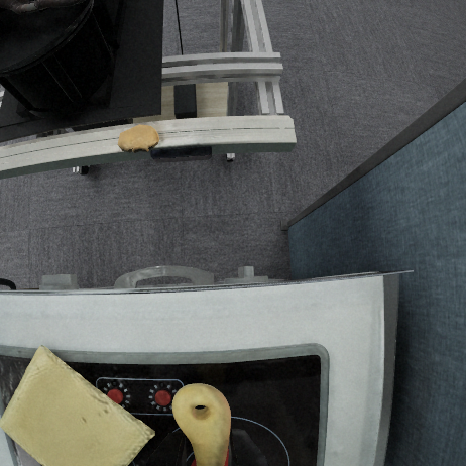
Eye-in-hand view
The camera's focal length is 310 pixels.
Input: Determine whether the yellow cloth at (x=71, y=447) is positioned to the right of the gripper in the frame.
Output: no
Input: Along the line the hand is pointing, how far ahead of the fingertips does the yellow cloth lie, in meters? Just the number.
Output: 0.05
